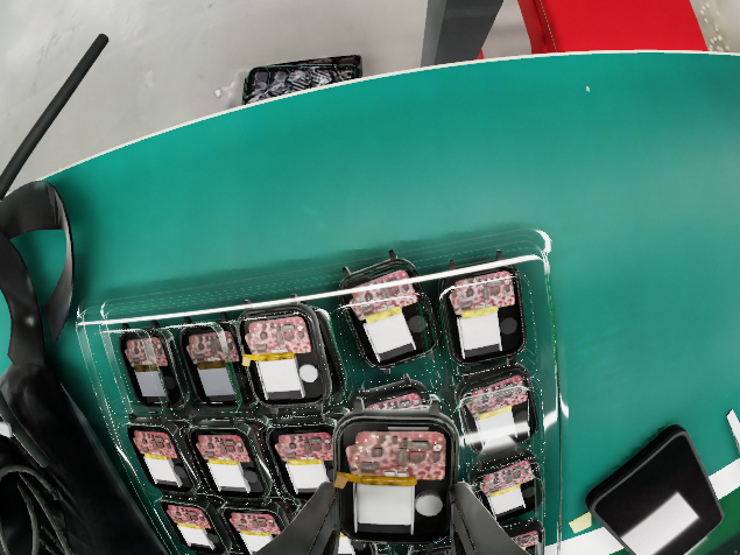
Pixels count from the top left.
Q: What's the offset between my fingertips and the black bag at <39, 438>, per axis of my own frame? Use a full sentence.
A: The black bag is 8 inches left, 2 inches down and 1 inch forward.
Q: What's the offset between my fingertips and the black phone at <652, 497>, per axis of my own frame? Use a full sentence.
A: The black phone at <652, 497> is 7 inches right, 4 inches down and 2 inches forward.
Q: What's the offset between my fingertips and the clear plastic tray at <181, 338>, per axis of my own frame? Use a full sentence.
A: The clear plastic tray at <181, 338> is 4 inches left, 1 inch up and 3 inches forward.
